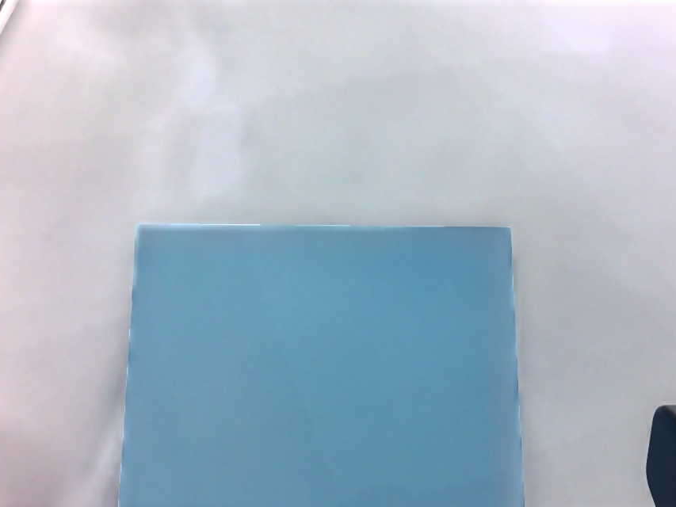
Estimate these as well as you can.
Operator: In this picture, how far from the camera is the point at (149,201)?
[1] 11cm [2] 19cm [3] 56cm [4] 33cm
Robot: [2] 19cm
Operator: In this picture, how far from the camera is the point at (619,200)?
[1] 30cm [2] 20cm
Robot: [2] 20cm
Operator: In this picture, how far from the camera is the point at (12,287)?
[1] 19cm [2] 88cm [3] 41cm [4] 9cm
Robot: [1] 19cm
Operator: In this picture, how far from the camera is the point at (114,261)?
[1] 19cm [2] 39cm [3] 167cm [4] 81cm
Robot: [1] 19cm
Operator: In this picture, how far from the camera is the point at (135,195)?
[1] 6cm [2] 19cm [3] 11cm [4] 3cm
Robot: [2] 19cm
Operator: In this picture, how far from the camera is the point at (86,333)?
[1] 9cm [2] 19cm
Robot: [2] 19cm
